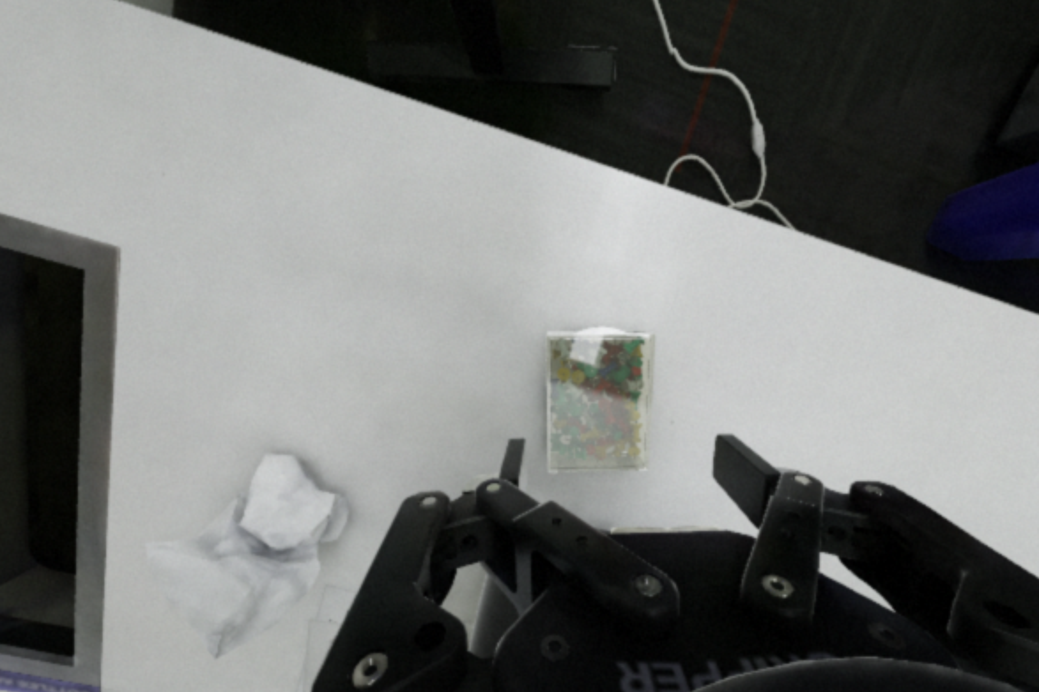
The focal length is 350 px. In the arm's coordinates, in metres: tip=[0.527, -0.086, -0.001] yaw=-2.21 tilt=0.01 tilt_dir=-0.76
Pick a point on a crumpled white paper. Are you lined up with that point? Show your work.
Crumpled white paper: at (250, 588)
Spot straight below the gripper: (599, 408)
Gap right in the picture ≈ -0.200 m
Gap up in the picture ≈ -0.088 m
Picture right, in the arm's axes = (cos(yaw), sin(yaw)) = (cos(-2.21), sin(-2.21)) = (-0.597, -0.803)
Picture up, in the arm's axes = (-sin(yaw), cos(yaw)) = (0.803, -0.597)
Move = gap right · picture right + gap up · picture up = -0.200 · (-0.597, -0.803) + (-0.088) · (0.803, -0.597) = (0.049, 0.213) m
Target = tip + move = (0.527, -0.086) + (0.049, 0.213) = (0.576, 0.127) m
Distance to move = √(0.049² + 0.213²) = 0.219 m
Lined up (within 0.02 m)? 0.219 ≥ 0.02, so no
